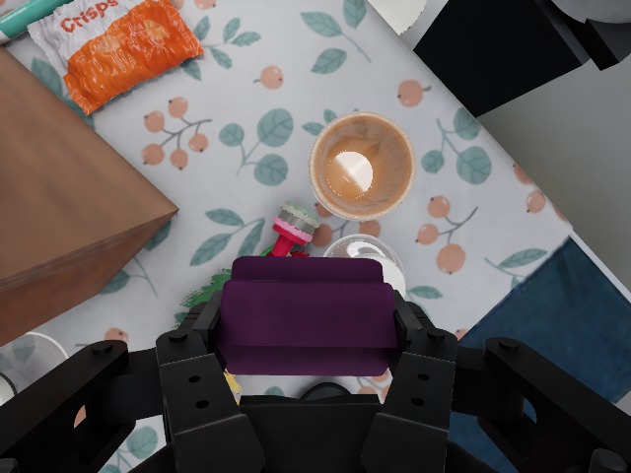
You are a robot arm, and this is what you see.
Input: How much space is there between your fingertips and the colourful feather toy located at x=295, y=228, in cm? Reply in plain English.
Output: The distance from the fingertips to the colourful feather toy located at x=295, y=228 is 17.4 centimetres.
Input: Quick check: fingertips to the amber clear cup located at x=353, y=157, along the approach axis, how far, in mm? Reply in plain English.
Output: For the fingertips to be even with the amber clear cup located at x=353, y=157, the arm must advance 203 millimetres.
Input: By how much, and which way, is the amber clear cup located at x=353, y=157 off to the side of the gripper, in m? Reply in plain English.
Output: Relative to the jaws, the side-to-side position of the amber clear cup located at x=353, y=157 is 0.043 metres right.
